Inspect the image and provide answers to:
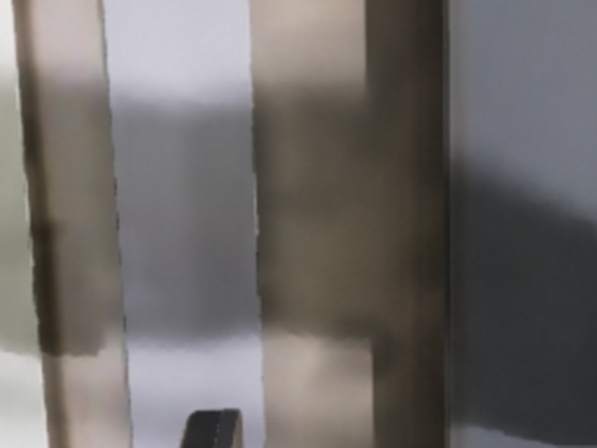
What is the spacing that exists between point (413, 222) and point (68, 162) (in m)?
0.05

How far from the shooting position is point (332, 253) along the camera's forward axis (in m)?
0.22

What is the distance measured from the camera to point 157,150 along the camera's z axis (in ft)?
0.70

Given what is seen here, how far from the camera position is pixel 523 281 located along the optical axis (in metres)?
0.20

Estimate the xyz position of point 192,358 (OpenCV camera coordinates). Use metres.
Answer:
(-0.015, 0.019, 0.225)

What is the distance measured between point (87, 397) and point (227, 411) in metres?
0.06

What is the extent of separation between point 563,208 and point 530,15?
0.03 meters

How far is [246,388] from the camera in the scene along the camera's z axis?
0.23 metres

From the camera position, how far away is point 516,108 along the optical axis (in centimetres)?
18.9

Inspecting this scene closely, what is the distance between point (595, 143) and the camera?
0.19m

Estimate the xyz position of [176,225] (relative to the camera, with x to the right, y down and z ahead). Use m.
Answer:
(-0.017, 0.000, 0.217)

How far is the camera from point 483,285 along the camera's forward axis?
19.8 cm

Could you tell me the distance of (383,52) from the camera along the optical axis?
0.21m

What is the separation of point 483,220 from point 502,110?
0.049 feet

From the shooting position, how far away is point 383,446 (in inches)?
9.04

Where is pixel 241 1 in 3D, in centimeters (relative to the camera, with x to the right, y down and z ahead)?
(-0.8, -3.0, 20.4)

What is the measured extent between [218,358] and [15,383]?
0.03 metres

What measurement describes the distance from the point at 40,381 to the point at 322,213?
50mm
